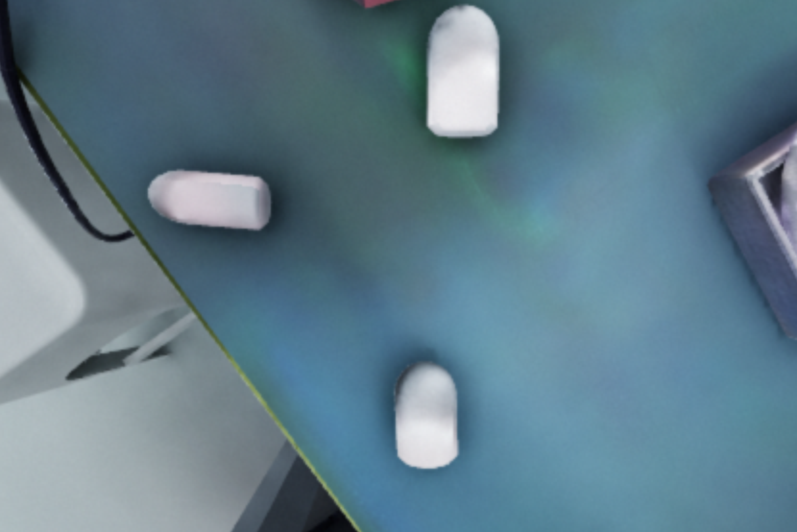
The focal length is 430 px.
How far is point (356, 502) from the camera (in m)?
0.16
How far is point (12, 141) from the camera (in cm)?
48.0
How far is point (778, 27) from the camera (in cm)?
13.4
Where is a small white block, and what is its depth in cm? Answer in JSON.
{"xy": [473, 73], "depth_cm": 12.2}
